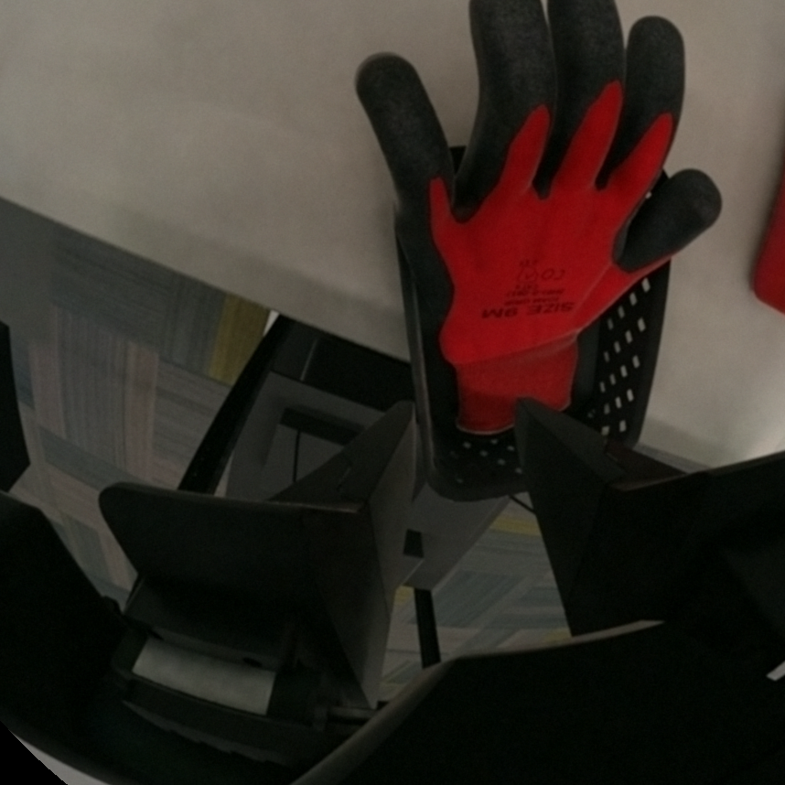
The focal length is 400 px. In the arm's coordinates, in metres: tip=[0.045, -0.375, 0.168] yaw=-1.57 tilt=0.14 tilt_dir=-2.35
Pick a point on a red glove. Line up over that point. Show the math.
Red glove: pixel (553, 247)
Going straight down, the gripper lands at: (421, 284)
Offset right in the image ≈ 0.048 m
Offset up in the image ≈ 0.035 m
Image right, in the arm's axes = (cos(yaw), sin(yaw)) = (cos(-1.57), sin(-1.57)) = (0.001, -1.000)
Image up, in the arm's axes = (-sin(yaw), cos(yaw)) = (1.000, 0.001)
Move = offset right · image right + offset up · image up = 0.048 · (0.001, -1.000) + 0.035 · (1.000, 0.001) = (0.035, -0.048) m
Goal = tip + move = (0.045, -0.375) + (0.035, -0.048) = (0.080, -0.423) m
Length of the move = √(0.035² + (-0.048)²) = 0.059 m
Lined up before the move (within 0.02 m)? 0.059 ≥ 0.02, so no
